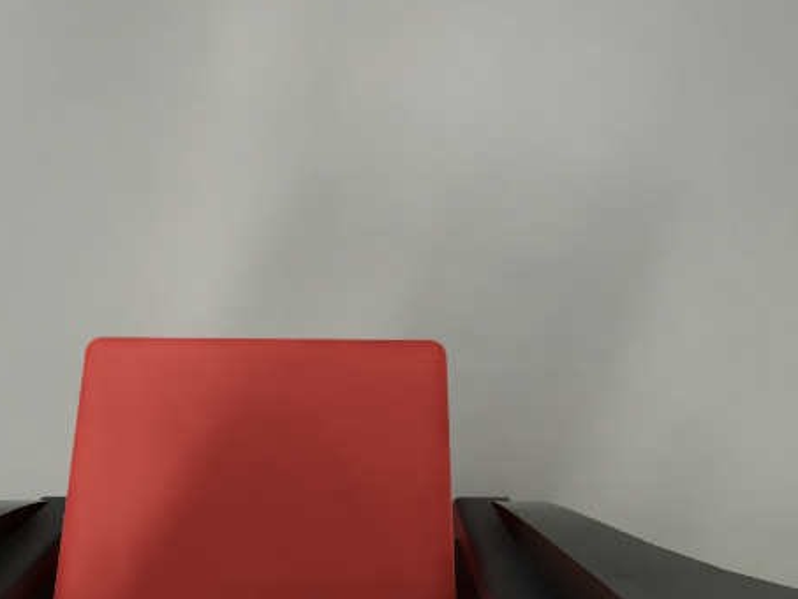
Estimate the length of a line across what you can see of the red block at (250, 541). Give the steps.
True size ~ 3.7 cm
Endpoints: (61, 540), (454, 543)
Apparent size = sqrt((454 - 61)**2 + (543 - 540)**2) = 393 px
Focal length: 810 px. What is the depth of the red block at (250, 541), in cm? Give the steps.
Depth = focal length * true size / apparent size = 810 * 3.7 / 393 = 7.6 cm
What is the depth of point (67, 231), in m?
0.182
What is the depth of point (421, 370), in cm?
8.1
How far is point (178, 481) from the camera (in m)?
0.078
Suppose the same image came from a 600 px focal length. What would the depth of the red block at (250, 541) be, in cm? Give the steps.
Depth = focal length * true size / apparent size = 600 * 3.7 / 393 = 5.6 cm
